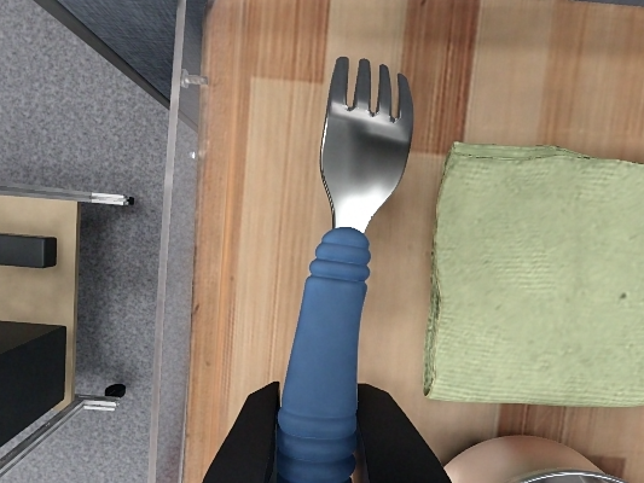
> Not the pixel distance, the real one: how far is point (326, 59) from point (400, 195)?
6.3 cm.
> what depth is the green cloth at (586, 326) at
13.5 cm.
> Depth check: which is nearer the camera, point (92, 213) or the blue-handled utensil at (318, 396)?
The blue-handled utensil at (318, 396).
> what is distance of point (370, 131) to the camera
8.7 cm.
> Point (568, 135): less than 30 cm from camera? Return a boolean.
True
> Does point (469, 281) fall at a range of less than 10 cm from the camera? Return a boolean.
False
> Say which is more distant from the camera: point (400, 195) or point (41, 36).
Point (41, 36).
> If I'm looking through this camera, how far away is point (326, 59)?
13.2 cm.
